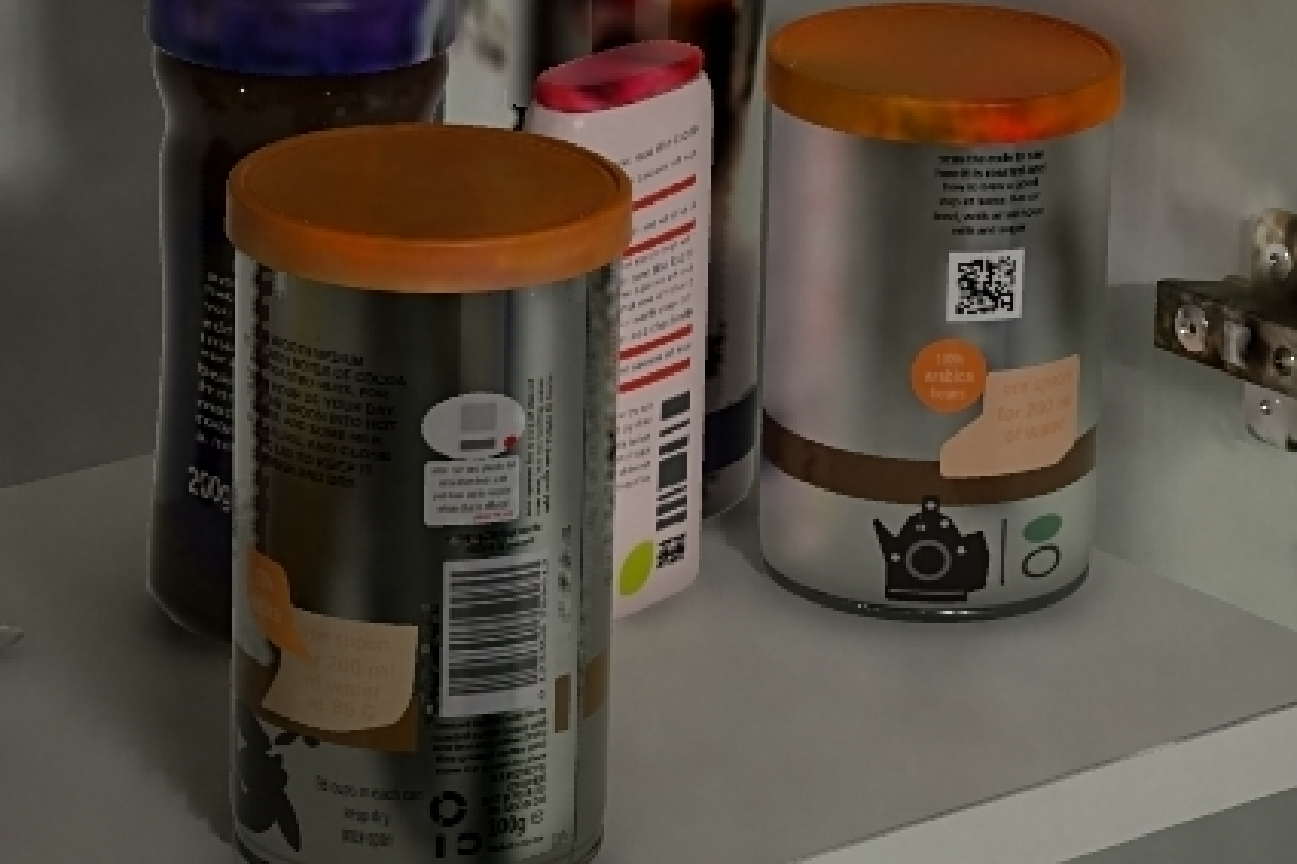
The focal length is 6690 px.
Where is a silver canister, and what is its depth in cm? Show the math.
Position in the image: (483, 483)
Edges: (232, 555), (613, 560)
Apparent size = √((613 - 232)² + (560 - 555)²) = 381 px
Physical size ≈ 7.1 cm
Depth = focal length · physical size / apparent size = 6690 · 7.1 / 381 = 124.7 cm
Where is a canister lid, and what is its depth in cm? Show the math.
Position in the image: (550, 187)
Edges: (225, 207), (631, 207)
Apparent size = 631 - 225 = 406 px
Physical size ≈ 7.5 cm
Depth = focal length · physical size / apparent size = 6690 · 7.5 / 406 = 123.6 cm
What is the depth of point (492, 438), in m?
1.231
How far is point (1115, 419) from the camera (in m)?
1.445
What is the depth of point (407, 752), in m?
1.245
